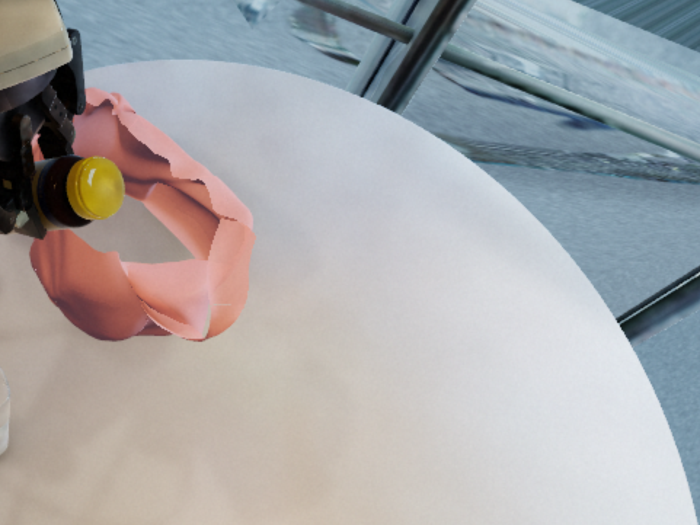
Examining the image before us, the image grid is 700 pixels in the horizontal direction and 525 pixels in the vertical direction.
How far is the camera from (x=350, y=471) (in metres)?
0.665

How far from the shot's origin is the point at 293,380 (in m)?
0.688

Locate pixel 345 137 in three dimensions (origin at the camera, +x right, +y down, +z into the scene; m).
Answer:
(-0.010, -0.174, 0.910)

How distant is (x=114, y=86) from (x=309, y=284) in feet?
1.163

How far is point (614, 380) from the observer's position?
866 mm

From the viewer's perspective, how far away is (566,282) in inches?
36.39

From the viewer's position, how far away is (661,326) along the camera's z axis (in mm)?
1837

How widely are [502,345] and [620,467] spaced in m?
0.161

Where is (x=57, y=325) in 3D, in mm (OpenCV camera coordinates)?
(-282, 60, 609)

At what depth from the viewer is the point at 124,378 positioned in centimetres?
61.3

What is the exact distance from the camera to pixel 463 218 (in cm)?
91.4

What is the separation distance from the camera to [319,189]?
83.9cm

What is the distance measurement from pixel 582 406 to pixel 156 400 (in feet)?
1.563

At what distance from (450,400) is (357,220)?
23.1 cm

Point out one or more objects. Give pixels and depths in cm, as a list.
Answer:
- pink bag (115, 285): 52.6 cm
